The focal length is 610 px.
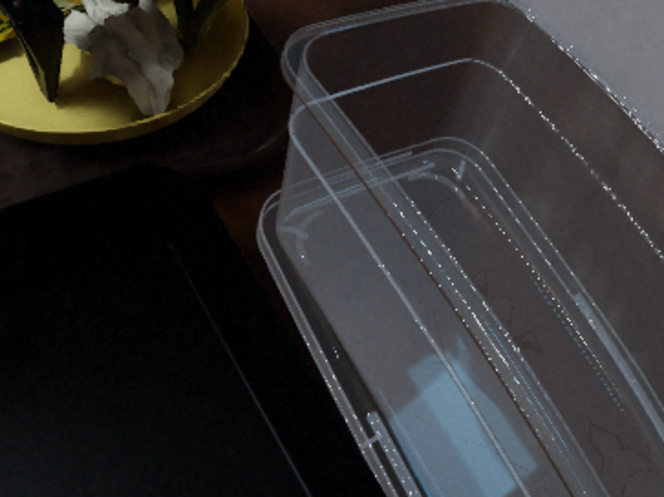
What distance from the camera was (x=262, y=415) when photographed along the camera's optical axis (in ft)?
0.77

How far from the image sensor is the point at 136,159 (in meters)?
0.28

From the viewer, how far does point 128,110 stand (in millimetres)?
294

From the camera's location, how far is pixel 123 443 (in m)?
0.21

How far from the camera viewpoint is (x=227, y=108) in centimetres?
31.5

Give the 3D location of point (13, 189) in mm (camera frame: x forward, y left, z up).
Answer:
(256, 148, 26)

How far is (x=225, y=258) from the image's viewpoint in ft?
0.75

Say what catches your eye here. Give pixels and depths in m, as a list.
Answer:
- crumpled white paper tissue (127, 41): 0.290 m

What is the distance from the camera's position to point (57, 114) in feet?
0.93

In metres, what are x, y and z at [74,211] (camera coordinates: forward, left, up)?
(0.225, 0.101, 0.014)

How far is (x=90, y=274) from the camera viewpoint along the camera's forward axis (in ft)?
0.81
